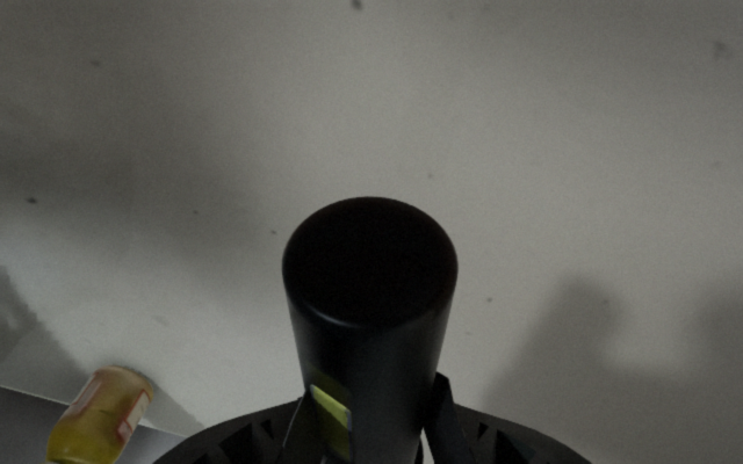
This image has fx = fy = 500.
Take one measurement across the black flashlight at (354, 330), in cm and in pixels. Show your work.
Physical size ≈ 2.3 cm
Endpoints: (292, 330), (445, 330)
Apparent size = 445 - 292 = 153 px
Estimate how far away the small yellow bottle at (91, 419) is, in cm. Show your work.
Physical size ≈ 4.0 cm
Endpoints: (69, 407), (128, 441)
Apparent size = sqrt((128 - 69)^2 + (441 - 407)^2) = 68 px
Depth = focal length * physical size / apparent size = 500 * 4.0 / 68 = 29.4 cm
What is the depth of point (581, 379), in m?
0.257
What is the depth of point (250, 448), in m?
0.091
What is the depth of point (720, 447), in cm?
27.2
